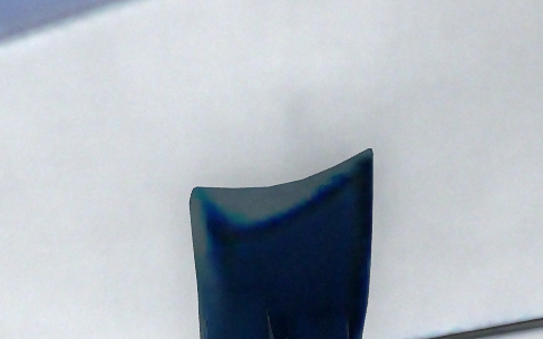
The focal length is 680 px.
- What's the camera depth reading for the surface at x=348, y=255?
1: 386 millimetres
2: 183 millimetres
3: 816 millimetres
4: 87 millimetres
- 4
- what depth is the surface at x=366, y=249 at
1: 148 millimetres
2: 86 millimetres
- 2
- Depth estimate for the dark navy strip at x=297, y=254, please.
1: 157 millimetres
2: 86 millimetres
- 2
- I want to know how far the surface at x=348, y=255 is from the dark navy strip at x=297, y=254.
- 6 millimetres
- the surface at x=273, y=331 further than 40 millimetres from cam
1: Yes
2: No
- 1
